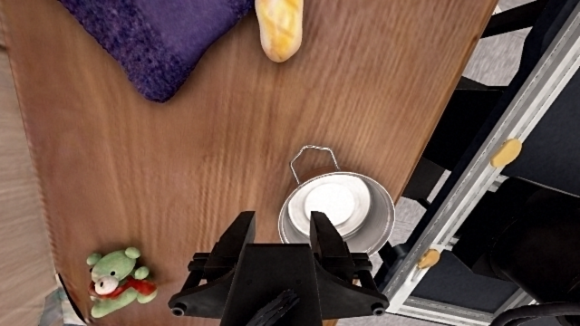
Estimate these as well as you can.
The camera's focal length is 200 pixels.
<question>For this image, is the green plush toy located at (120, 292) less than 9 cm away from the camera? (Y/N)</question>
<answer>N</answer>
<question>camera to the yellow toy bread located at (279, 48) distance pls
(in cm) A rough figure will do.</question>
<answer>Roughly 13 cm from the viewpoint.</answer>
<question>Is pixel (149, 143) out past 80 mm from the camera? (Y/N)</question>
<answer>Y</answer>
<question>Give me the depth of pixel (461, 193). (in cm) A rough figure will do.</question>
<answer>Somewhere near 24 cm.</answer>
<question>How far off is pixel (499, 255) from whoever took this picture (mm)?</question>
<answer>It's about 221 mm away.</answer>
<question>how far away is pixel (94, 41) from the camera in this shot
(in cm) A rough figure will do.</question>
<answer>15 cm, roughly.</answer>
